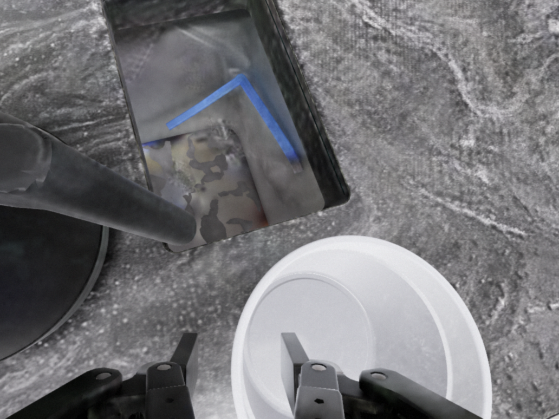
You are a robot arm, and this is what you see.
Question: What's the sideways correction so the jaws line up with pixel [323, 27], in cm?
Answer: Close to 7.6 cm to the right.

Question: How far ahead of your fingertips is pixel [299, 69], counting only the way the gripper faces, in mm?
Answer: About 104 mm.

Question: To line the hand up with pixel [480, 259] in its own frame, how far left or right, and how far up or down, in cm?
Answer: The gripper should go 18.3 cm to the right and 3.6 cm up.

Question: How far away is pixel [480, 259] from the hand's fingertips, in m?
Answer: Around 0.205 m to pixel [480, 259].

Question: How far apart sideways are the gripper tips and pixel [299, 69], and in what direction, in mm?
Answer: Roughly 53 mm to the right for pixel [299, 69].

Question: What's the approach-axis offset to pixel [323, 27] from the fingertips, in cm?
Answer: I'd say 11.3 cm.

